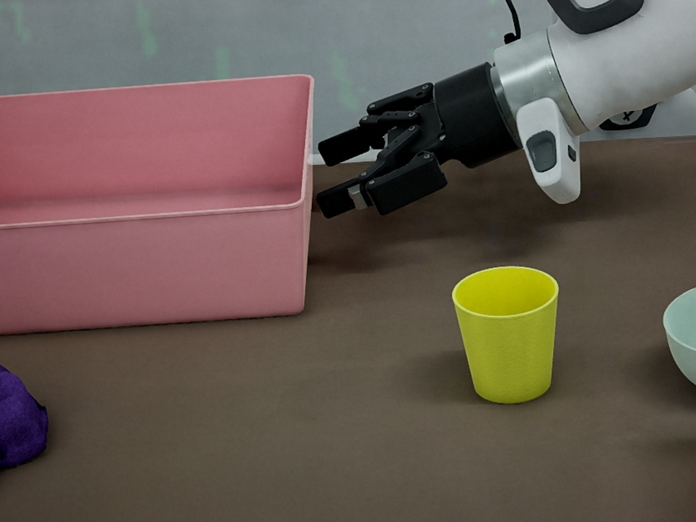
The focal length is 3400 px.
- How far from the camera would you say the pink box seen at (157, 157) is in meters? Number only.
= 2.83
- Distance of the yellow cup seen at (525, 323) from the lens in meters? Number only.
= 2.46
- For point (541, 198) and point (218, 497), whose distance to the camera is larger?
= point (541, 198)
